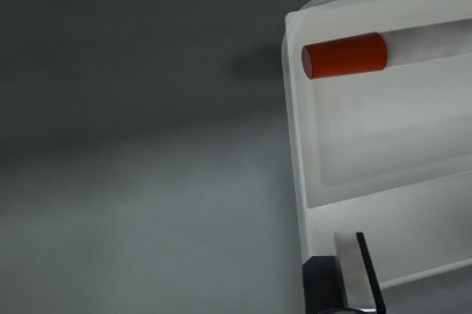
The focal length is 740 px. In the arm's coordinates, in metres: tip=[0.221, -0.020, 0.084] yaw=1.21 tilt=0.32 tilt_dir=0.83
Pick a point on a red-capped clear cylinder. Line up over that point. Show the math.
Red-capped clear cylinder: pixel (443, 39)
Where the gripper would land: (254, 84)
Offset right in the picture ≈ 0.073 m
Offset up in the picture ≈ 0.015 m
Picture right, in the arm's axes = (cos(yaw), sin(yaw)) = (cos(1.21), sin(1.21)) = (0.353, 0.936)
Picture up, in the arm's axes = (-sin(yaw), cos(yaw)) = (-0.936, 0.353)
Move = offset right * picture right + offset up * picture up = 0.073 * (0.353, 0.936) + 0.015 * (-0.936, 0.353) = (0.012, 0.074) m
Goal = tip + move = (0.221, -0.020) + (0.012, 0.074) = (0.233, 0.054) m
Distance to move = sqrt(0.012^2 + 0.074^2) = 0.075 m
Lined up before the move (within 0.02 m)? 0.075 >= 0.02, so no
